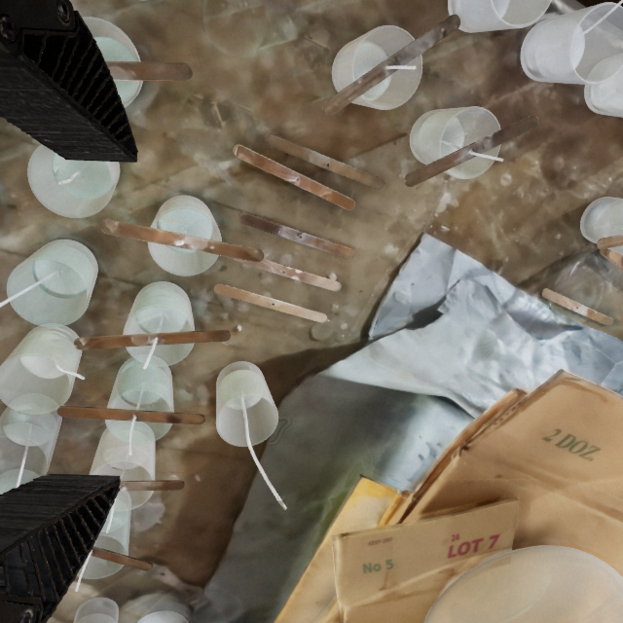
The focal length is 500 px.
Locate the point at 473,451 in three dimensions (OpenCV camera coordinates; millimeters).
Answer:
(142, 122, 436)

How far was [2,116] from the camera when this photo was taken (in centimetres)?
14.1

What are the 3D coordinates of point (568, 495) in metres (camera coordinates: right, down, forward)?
(0.246, 0.176, 0.476)

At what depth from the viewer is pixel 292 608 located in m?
0.527

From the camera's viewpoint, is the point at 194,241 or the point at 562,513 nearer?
the point at 194,241

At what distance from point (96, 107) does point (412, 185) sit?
0.301 metres

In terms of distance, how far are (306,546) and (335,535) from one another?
21.0 centimetres

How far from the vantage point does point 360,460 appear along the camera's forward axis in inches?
21.53

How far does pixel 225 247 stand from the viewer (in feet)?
1.277

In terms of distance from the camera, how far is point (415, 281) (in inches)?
20.26

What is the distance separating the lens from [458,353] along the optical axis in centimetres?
49.6

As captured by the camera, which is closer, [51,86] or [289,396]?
[51,86]

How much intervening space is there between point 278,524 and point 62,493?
1.576ft

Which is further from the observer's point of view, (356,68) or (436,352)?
(436,352)

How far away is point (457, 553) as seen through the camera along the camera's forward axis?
0.463 m

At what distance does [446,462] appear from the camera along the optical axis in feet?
1.464

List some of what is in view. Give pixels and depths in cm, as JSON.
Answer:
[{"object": "brown wooden wick holder", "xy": [229, 290], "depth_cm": 47.8}]

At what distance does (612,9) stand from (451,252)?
0.763 ft
